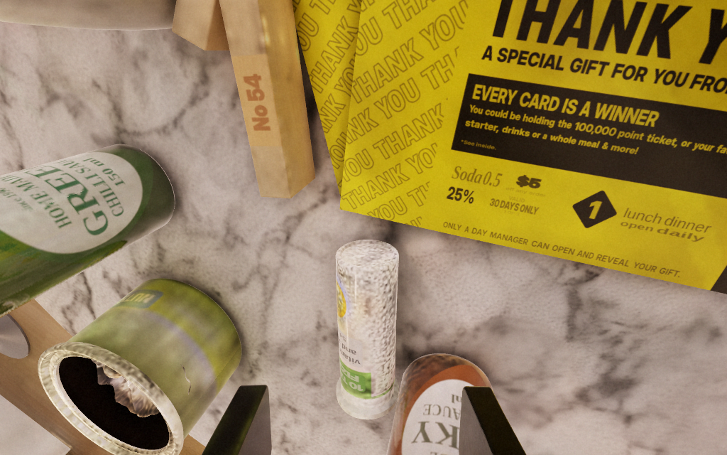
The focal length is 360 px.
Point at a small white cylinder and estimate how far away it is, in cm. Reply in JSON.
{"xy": [357, 342], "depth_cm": 16.5}
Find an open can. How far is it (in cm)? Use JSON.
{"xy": [185, 357], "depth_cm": 19.4}
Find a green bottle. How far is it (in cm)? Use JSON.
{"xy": [128, 188], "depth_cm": 16.9}
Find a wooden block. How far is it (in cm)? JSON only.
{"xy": [282, 148], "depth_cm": 13.8}
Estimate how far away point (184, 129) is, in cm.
17.8
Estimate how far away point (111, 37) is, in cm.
16.7
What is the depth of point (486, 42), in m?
0.121
